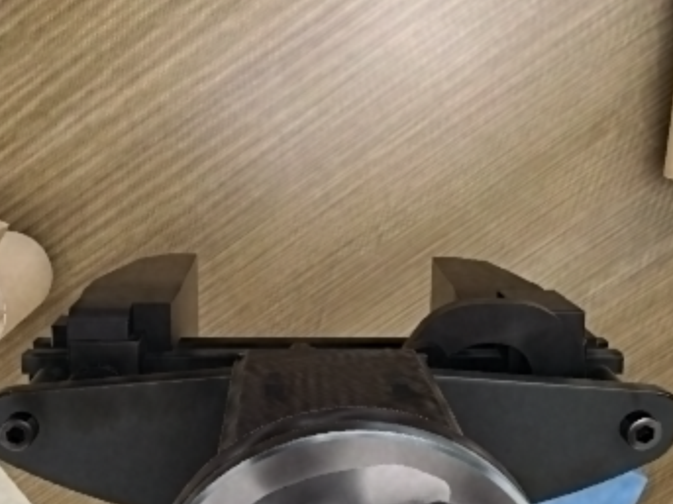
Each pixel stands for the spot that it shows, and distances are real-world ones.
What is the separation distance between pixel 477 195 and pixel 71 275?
14.0 centimetres

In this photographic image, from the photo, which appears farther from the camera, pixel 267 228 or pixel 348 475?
pixel 267 228

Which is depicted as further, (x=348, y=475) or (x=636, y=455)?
(x=636, y=455)

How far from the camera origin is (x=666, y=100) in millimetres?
270

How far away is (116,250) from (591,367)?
0.178 meters

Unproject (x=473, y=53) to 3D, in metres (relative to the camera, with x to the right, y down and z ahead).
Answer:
(0.044, -0.064, 0.264)

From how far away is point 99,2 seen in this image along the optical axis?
25.4 cm

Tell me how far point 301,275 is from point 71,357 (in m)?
0.151

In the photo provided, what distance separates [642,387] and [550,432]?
15 mm

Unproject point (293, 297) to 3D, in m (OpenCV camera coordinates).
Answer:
(-0.015, 0.015, 0.278)

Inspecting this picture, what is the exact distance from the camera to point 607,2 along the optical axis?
26.3cm

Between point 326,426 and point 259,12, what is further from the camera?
point 259,12

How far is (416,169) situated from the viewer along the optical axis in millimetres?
271

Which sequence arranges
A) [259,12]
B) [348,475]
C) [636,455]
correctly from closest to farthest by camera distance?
[348,475]
[636,455]
[259,12]

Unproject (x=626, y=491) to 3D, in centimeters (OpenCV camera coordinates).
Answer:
(9.1, 7.5, 26.5)

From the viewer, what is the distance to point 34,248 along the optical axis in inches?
10.38

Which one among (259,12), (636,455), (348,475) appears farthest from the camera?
(259,12)

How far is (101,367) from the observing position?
0.424 ft

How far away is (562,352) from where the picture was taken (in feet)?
0.425

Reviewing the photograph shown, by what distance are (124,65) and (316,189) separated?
7.4 cm

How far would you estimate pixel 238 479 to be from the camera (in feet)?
0.237

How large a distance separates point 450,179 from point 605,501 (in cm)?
11.3

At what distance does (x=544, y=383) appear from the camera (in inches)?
4.77
